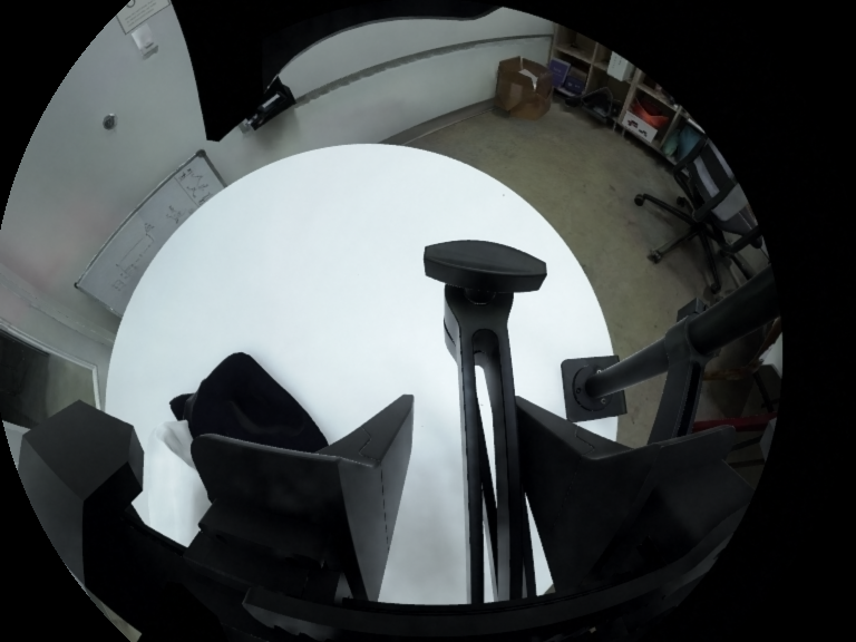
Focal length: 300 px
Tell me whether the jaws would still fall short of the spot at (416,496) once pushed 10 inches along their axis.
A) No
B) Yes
A) No
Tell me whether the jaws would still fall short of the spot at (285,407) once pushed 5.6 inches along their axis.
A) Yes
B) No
A) Yes
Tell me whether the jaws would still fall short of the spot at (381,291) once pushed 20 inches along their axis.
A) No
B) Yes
A) No
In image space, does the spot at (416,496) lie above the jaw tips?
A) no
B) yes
A) no
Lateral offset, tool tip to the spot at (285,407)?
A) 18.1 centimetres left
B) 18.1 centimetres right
A) 18.1 centimetres left
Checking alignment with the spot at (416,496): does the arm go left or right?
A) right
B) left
B) left
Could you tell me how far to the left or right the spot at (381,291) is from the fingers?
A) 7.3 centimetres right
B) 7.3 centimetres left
B) 7.3 centimetres left
